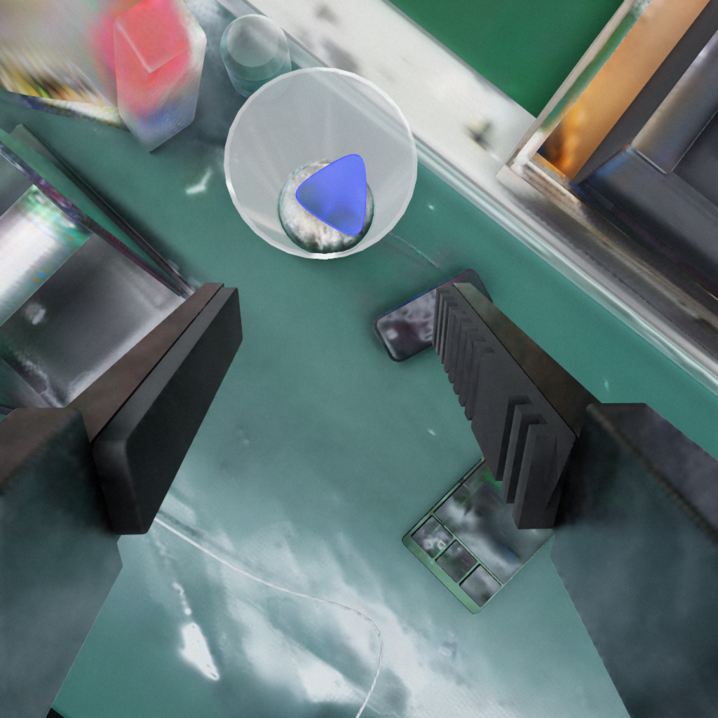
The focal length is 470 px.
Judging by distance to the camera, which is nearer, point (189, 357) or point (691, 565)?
point (691, 565)

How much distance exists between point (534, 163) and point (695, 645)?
0.704ft

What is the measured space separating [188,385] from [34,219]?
0.149 m

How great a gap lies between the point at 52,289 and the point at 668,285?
0.285 m

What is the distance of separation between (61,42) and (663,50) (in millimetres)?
287

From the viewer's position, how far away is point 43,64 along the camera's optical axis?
21.5 centimetres

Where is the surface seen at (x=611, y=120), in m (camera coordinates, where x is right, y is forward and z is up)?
(0.128, 0.239, 0.121)

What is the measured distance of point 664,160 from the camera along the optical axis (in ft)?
0.580

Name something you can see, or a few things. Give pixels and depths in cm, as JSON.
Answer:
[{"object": "red block", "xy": [172, 39], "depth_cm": 18.4}, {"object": "blue pry pick", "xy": [339, 196], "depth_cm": 23.1}, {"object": "translucent container", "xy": [353, 120], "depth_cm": 20.9}]

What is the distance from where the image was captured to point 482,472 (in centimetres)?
23.9

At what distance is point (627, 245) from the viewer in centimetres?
20.3

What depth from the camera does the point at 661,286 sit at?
223mm

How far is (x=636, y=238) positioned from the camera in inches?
8.21

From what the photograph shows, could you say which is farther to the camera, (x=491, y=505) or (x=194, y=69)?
(x=491, y=505)

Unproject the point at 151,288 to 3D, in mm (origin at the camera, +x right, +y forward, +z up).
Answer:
(-102, 232, 35)

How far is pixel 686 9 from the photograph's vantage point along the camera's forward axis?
242 mm

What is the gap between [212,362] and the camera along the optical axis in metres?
0.074

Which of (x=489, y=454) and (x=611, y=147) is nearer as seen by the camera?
(x=489, y=454)
